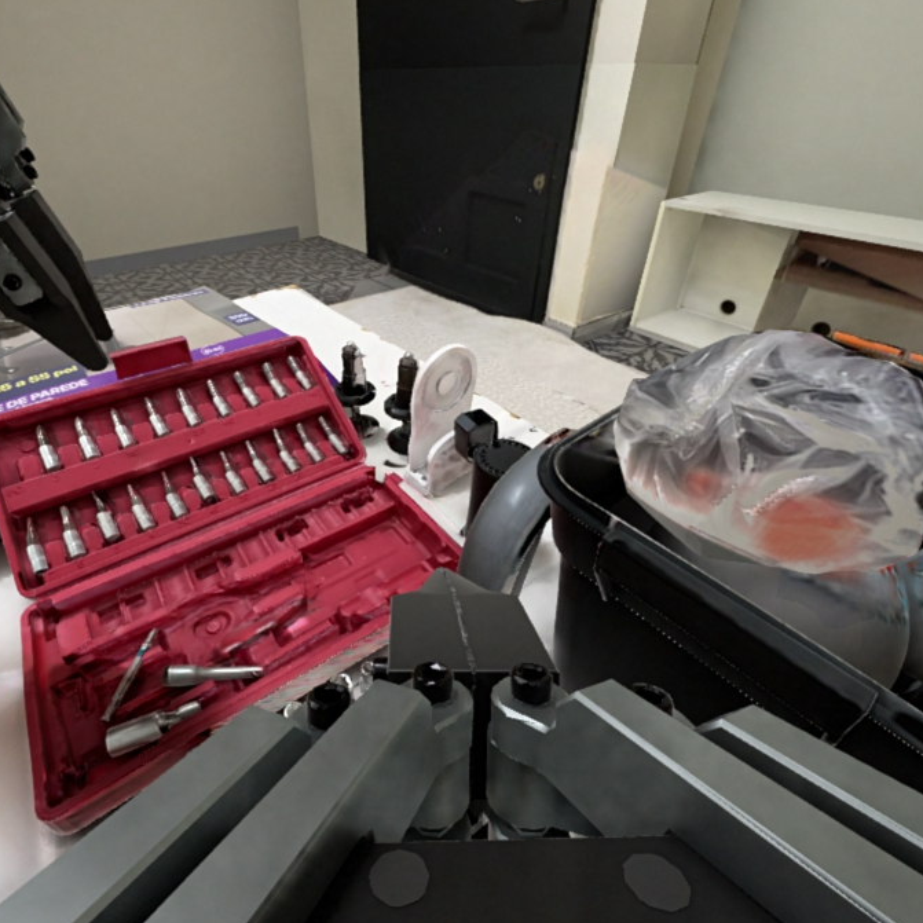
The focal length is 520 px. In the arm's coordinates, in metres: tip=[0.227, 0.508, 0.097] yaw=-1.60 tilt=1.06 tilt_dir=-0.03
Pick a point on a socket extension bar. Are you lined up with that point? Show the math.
Socket extension bar: pixel (226, 673)
Where the gripper would land if lowered straight down: (424, 813)
Offset right in the image ≈ -0.100 m
Offset up in the image ≈ 0.054 m
Image right, in the arm's axes = (cos(yaw), sin(yaw)) = (cos(-1.60), sin(-1.60)) = (-0.029, -1.000)
Image up, in the arm's axes = (-sin(yaw), cos(yaw)) = (1.000, -0.029)
Move = offset right × image right + offset up × image up = -0.100 × (-0.029, -1.000) + 0.054 × (1.000, -0.029) = (0.057, 0.098) m
New position = tip + move = (0.227, 0.508) + (0.057, 0.098) = (0.284, 0.606) m
Distance to move = √(0.057² + 0.098²) = 0.113 m
Lined up (within 0.02 m)? 0.113 ≥ 0.02, so no
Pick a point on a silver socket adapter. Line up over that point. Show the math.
Silver socket adapter: pixel (134, 731)
Where the gripper would land if lowered straight down: (424, 813)
Offset right in the image ≈ -0.132 m
Offset up in the image ≈ 0.023 m
Image right, in the arm's axes = (cos(yaw), sin(yaw)) = (cos(-1.60), sin(-1.60)) = (-0.029, -1.000)
Image up, in the arm's axes = (-sin(yaw), cos(yaw)) = (1.000, -0.029)
Move = offset right × image right + offset up × image up = -0.132 × (-0.029, -1.000) + 0.023 × (1.000, -0.029) = (0.027, 0.131) m
New position = tip + move = (0.227, 0.508) + (0.027, 0.131) = (0.254, 0.639) m
Distance to move = √(0.027² + 0.131²) = 0.134 m
Lined up before moving (within 0.02 m)? 0.134 ≥ 0.02, so no
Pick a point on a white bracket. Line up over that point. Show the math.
White bracket: pixel (438, 391)
Where the gripper would land if lowered straight down: (424, 813)
Offset right in the image ≈ 0.017 m
Offset up in the image ≈ 0.250 m
Image right, in the arm's axes = (cos(yaw), sin(yaw)) = (cos(-1.60), sin(-1.60)) = (-0.029, -1.000)
Image up, in the arm's axes = (-sin(yaw), cos(yaw)) = (1.000, -0.029)
Move = offset right × image right + offset up × image up = 0.017 × (-0.029, -1.000) + 0.250 × (1.000, -0.029) = (0.250, -0.024) m
New position = tip + move = (0.227, 0.508) + (0.250, -0.024) = (0.477, 0.484) m
Distance to move = √(0.250² + (-0.024)²) = 0.251 m
Lined up before moving (within 0.02 m)? 0.251 ≥ 0.02, so no
